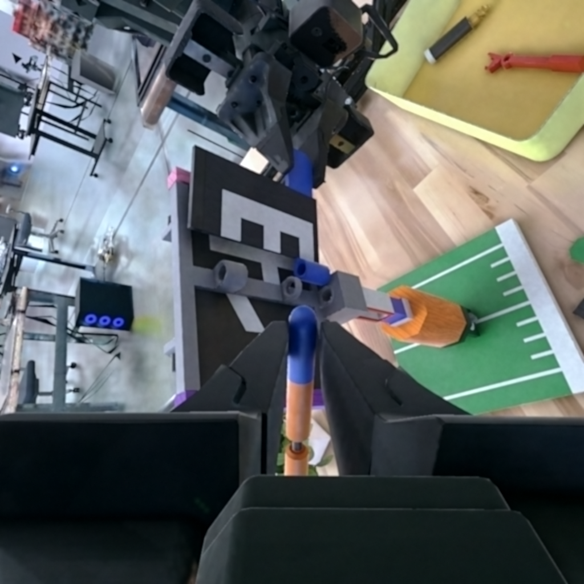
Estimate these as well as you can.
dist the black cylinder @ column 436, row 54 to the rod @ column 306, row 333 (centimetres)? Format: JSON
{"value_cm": 51.8}
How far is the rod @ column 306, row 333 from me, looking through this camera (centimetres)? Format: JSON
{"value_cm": 10.6}
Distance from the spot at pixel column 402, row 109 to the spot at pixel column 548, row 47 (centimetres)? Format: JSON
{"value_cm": 17.4}
